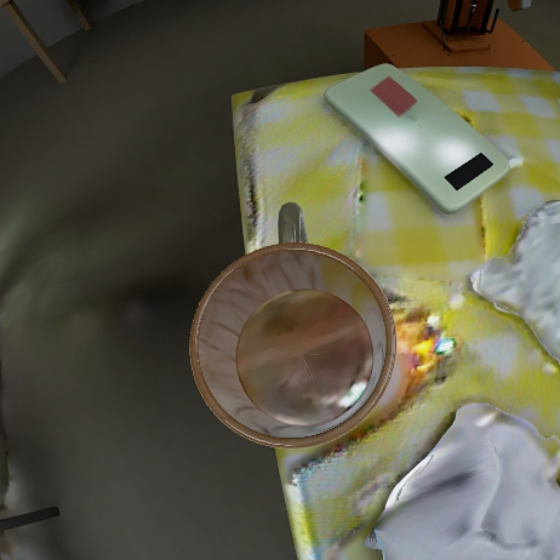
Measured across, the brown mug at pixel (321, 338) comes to 8 centimetres.
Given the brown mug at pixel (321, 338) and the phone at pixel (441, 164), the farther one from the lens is the phone.
